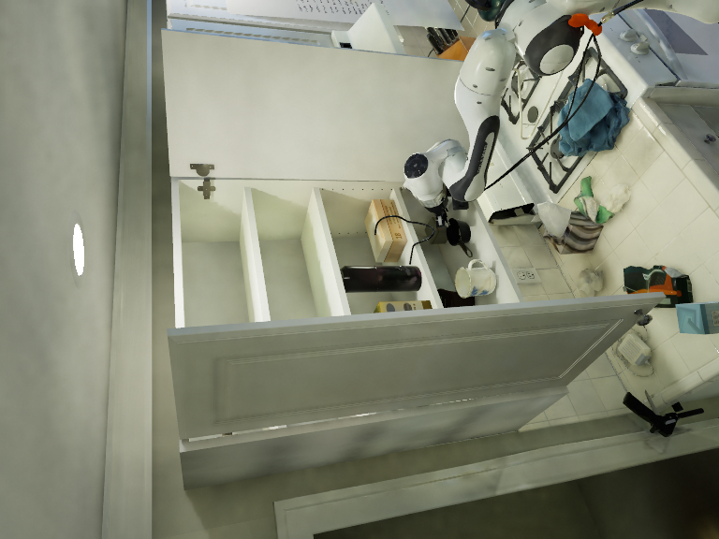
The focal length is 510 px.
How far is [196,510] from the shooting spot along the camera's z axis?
1189mm

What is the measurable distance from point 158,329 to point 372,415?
0.685m

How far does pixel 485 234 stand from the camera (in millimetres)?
1564

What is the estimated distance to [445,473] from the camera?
1364 mm

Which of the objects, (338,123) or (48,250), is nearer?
(48,250)

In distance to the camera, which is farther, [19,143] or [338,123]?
[338,123]

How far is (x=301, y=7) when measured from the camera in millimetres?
2016

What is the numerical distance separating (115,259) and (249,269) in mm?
390

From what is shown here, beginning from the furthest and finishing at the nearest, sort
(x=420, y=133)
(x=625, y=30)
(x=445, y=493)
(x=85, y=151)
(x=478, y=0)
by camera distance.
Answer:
1. (x=478, y=0)
2. (x=625, y=30)
3. (x=420, y=133)
4. (x=445, y=493)
5. (x=85, y=151)

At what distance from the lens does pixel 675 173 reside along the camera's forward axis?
1.471 metres

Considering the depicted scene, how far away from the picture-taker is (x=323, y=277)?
1.467 m

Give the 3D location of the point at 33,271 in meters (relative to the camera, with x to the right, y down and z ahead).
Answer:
(-0.433, 0.003, 0.681)

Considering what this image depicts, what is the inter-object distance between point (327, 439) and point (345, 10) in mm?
1709

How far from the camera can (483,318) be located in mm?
879

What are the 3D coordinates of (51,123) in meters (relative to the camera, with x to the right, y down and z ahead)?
(-0.488, -0.230, 0.812)

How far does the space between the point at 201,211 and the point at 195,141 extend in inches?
9.70

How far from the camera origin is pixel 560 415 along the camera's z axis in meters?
1.561
